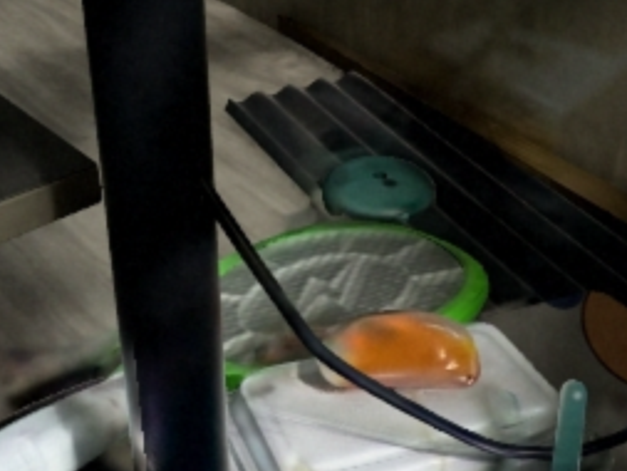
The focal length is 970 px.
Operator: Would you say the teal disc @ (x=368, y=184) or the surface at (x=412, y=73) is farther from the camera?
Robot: surface at (x=412, y=73)
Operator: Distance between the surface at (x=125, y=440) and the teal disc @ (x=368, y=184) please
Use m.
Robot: 0.332
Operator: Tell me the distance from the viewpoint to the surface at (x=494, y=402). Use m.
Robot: 0.478
